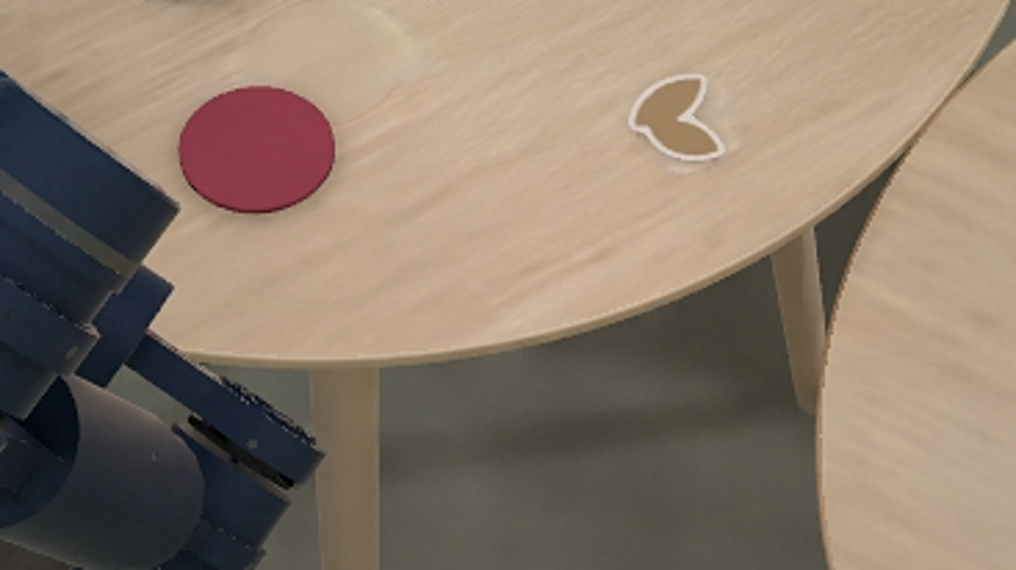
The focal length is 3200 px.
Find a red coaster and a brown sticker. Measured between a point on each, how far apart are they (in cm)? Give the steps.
Red coaster: pixel (222, 161), depth ≈ 190.2 cm
Brown sticker: pixel (679, 134), depth ≈ 192.7 cm
Difference across the image ≈ 27.3 cm
Depth difference = 192.7 − 190.2 = 2.5 cm
Total distance = √(difference across the image² + depth difference²) = √(27.3² + 2.5²) = 27.4 cm
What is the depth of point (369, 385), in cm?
212.5
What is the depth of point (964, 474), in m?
1.797
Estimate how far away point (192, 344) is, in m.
1.832
